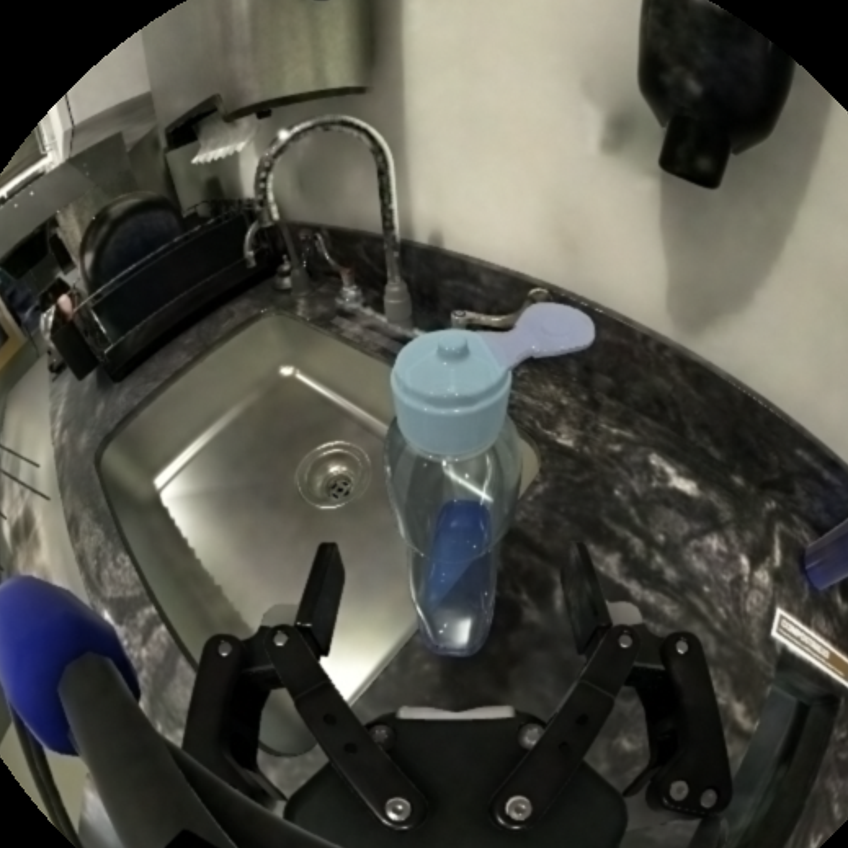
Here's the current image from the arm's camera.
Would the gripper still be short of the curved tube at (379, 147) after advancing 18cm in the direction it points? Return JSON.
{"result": true}

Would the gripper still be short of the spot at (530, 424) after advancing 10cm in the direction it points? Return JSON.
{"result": true}

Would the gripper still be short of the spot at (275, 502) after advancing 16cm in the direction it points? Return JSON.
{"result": true}

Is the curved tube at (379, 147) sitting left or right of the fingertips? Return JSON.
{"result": "left"}

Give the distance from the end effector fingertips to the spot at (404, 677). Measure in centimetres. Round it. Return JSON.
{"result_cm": 17}

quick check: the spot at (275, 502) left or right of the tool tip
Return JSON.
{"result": "left"}

